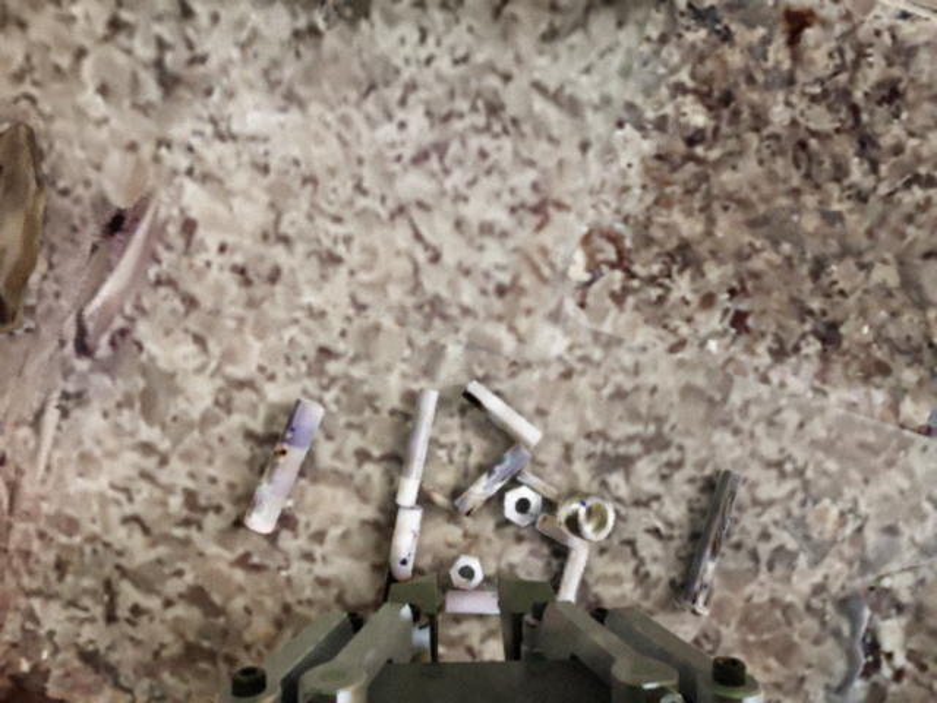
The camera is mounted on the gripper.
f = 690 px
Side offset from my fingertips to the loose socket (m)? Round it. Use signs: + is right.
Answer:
0.04
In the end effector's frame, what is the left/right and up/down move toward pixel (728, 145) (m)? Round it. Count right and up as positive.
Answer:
0.09, 0.15
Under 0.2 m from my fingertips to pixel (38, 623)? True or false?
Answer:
true
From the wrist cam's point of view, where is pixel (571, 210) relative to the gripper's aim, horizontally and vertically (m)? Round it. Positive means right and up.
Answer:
0.04, 0.12
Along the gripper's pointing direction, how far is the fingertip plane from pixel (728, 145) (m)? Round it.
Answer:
0.01
